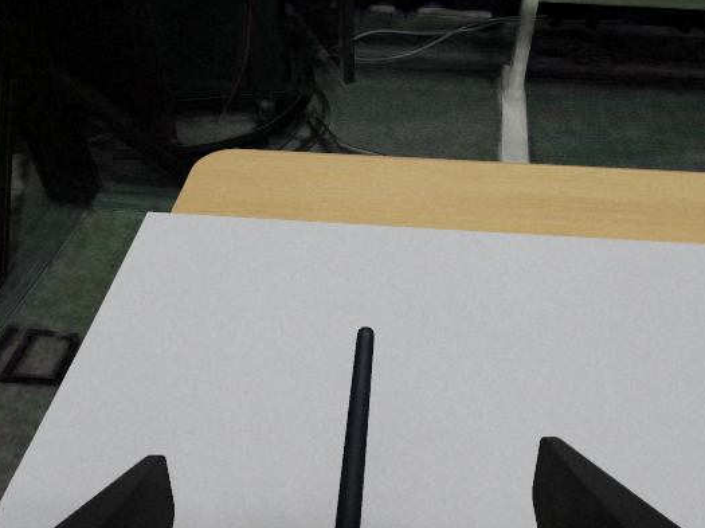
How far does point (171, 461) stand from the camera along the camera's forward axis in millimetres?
251

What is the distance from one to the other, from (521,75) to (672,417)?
1.46 meters

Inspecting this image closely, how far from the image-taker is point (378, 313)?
306 millimetres

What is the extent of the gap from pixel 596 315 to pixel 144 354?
21.3 cm

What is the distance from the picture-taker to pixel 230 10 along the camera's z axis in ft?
4.77

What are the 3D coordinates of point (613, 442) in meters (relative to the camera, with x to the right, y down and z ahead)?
(0.105, 0.072, 0.253)

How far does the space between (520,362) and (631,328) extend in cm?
6.0

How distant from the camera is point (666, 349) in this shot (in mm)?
286

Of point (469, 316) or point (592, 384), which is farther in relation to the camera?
point (469, 316)

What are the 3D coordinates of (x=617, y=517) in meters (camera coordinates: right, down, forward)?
(0.033, 0.031, 0.077)

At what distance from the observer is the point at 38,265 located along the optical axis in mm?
1234

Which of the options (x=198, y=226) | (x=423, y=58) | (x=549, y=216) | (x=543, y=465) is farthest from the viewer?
(x=423, y=58)

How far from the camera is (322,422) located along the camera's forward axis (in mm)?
262

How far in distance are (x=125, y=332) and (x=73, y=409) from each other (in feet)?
0.14

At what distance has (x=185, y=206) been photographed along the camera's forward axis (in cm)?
40.3

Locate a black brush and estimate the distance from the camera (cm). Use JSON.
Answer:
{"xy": [355, 484], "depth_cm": 14.4}

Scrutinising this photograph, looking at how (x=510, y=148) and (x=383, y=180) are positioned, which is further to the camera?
(x=510, y=148)

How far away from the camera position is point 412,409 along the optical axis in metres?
0.27
